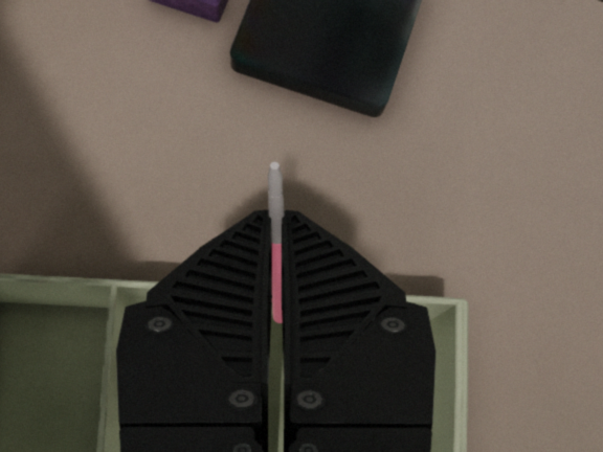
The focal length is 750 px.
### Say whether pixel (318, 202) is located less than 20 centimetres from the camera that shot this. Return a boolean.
False

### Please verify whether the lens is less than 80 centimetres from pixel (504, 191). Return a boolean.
True

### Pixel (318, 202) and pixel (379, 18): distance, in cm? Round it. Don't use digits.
Eleven centimetres

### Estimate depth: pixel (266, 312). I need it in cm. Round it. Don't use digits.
Fifteen centimetres

